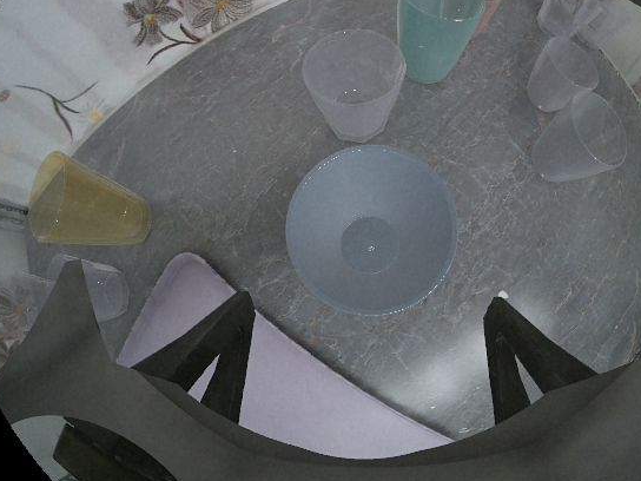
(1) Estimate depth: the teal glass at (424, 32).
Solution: 21.8 centimeters
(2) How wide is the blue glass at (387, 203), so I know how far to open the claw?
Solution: 8.3 centimeters
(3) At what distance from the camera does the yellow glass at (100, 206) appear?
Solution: 18.8 centimeters
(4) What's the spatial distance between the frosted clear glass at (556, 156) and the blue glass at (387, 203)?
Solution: 17.4 centimeters
